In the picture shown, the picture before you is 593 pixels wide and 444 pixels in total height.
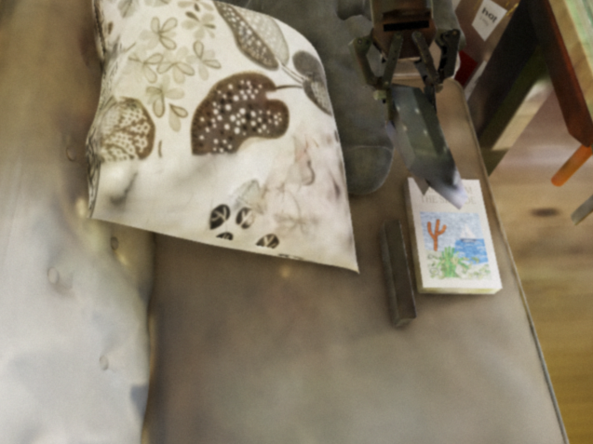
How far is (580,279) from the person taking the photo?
131.8 centimetres

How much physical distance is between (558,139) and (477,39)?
0.457 metres

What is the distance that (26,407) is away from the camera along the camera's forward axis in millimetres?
498

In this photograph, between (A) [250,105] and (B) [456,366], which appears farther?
(B) [456,366]

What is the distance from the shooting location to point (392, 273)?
76.4 centimetres

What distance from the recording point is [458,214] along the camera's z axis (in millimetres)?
837

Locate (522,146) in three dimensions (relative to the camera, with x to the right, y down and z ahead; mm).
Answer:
(673, -224, 1499)

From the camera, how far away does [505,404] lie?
2.401ft

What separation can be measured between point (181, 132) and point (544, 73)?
63.1 cm

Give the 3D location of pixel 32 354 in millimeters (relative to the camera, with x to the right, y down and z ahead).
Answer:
(-269, 134, 516)

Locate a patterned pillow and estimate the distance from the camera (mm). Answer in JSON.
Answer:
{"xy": [207, 139], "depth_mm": 636}

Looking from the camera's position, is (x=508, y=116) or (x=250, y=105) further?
(x=508, y=116)

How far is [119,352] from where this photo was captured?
0.681 metres

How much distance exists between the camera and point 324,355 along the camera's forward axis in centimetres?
74.7

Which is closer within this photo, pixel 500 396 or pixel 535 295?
pixel 500 396

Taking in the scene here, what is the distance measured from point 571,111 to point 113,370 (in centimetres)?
71.4

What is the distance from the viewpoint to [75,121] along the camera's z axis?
0.665 m

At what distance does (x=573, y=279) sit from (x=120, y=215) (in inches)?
46.65
